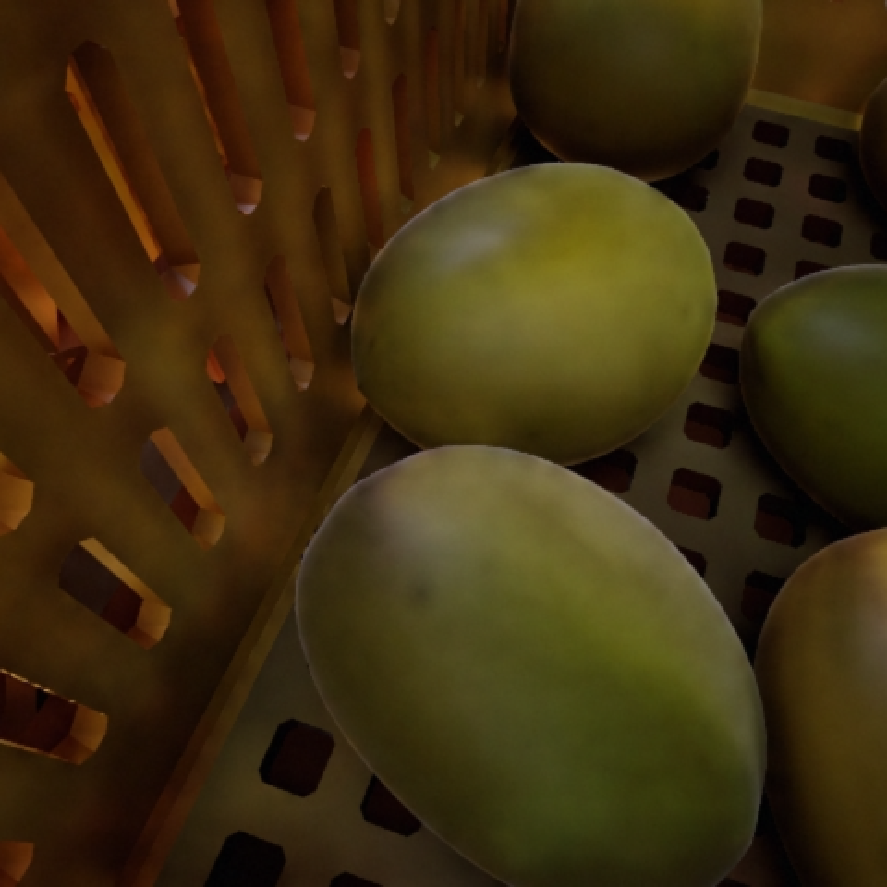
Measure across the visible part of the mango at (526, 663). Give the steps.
Real span ≈ 7.2 cm
Edges: (351, 488), (731, 868)
Span in the image = √((731 - 351)² + (868 - 488)²) = 537 px
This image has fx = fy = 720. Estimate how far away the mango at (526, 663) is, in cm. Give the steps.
Distance from the camera = focal length · real span / span in the image = 720 · 7.2 / 537 = 9.7 cm
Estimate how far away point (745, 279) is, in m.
0.191
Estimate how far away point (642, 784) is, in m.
0.088
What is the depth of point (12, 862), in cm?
9.0
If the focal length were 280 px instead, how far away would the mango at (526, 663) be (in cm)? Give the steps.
Distance from the camera = focal length · real span / span in the image = 280 · 7.2 / 537 = 3.8 cm
